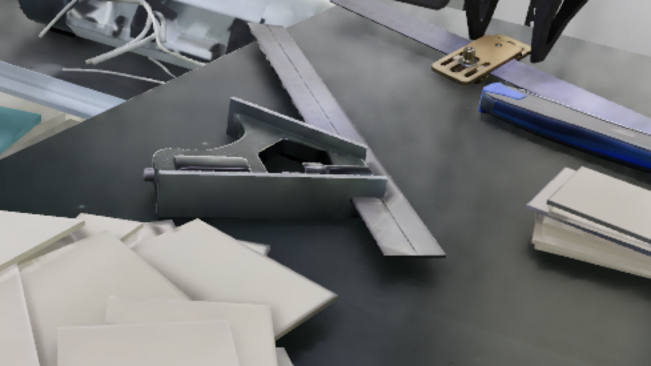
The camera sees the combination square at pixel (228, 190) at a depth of 13 inches.
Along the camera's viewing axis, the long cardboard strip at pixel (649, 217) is 14 inches out.
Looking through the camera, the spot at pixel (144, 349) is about 9 inches away.
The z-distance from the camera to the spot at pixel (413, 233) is 13 inches.
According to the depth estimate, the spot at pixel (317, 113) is 17 inches from the camera.
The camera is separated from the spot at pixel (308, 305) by 11 inches.
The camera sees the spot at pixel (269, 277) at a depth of 11 inches.
